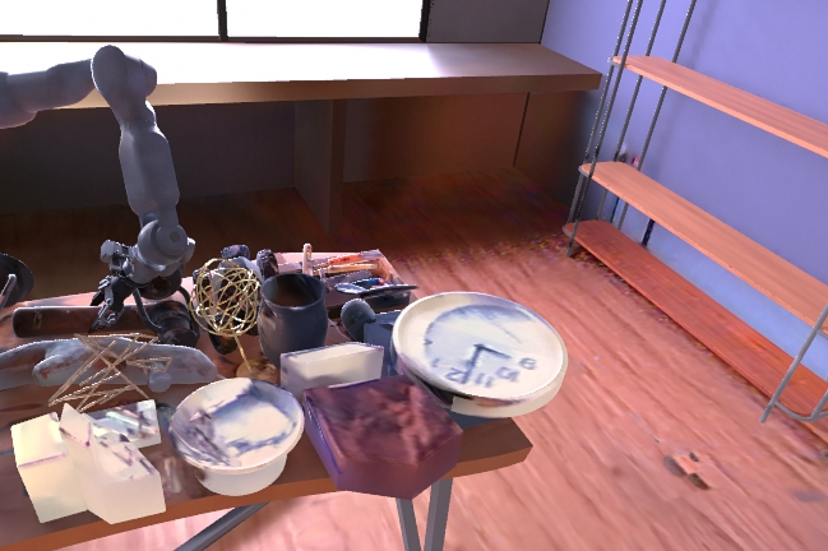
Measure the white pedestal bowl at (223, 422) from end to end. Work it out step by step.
Actual span ~ 23.1 cm
Endpoints: (192, 468), (289, 392)
Span in pixels = sqrt((289 - 192)**2 + (468 - 392)**2) = 123 px
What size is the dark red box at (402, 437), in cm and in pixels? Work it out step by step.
Actual span ~ 27.9 cm
Endpoints: (316, 450), (461, 429)
Span in pixels = sqrt((461 - 316)**2 + (450 - 429)**2) = 147 px
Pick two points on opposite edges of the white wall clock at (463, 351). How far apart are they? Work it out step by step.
Actual span ~ 37.2 cm
Endpoints: (391, 333), (563, 376)
Span in pixels = sqrt((563 - 391)**2 + (376 - 333)**2) = 177 px
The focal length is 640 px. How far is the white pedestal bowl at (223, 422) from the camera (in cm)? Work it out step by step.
Depth = focal length * actual span / span in pixels = 640 * 23.1 / 123 = 120.2 cm
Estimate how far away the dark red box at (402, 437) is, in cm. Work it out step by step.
Depth = focal length * actual span / span in pixels = 640 * 27.9 / 147 = 121.5 cm
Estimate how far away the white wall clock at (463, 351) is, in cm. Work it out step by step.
Depth = focal length * actual span / span in pixels = 640 * 37.2 / 177 = 134.5 cm
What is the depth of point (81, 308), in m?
1.433
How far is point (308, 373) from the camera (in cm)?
126.6
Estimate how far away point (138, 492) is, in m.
1.046
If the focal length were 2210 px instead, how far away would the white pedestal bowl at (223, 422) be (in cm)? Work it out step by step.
Depth = focal length * actual span / span in pixels = 2210 * 23.1 / 123 = 415.0 cm
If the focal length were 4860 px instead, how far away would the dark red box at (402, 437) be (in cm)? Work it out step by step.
Depth = focal length * actual span / span in pixels = 4860 * 27.9 / 147 = 922.4 cm
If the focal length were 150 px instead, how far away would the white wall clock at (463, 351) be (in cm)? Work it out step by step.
Depth = focal length * actual span / span in pixels = 150 * 37.2 / 177 = 31.5 cm
